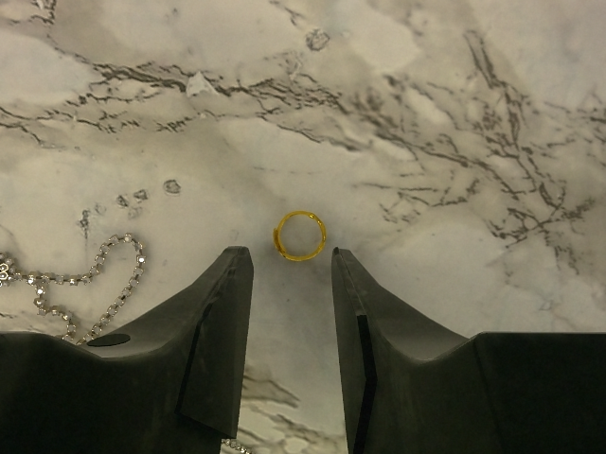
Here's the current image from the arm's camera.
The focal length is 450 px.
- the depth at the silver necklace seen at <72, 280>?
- 0.170 m
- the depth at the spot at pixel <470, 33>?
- 0.152 m
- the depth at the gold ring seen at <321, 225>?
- 0.165 m
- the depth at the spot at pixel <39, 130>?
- 0.160 m
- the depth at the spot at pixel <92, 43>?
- 0.152 m
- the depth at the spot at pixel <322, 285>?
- 0.175 m
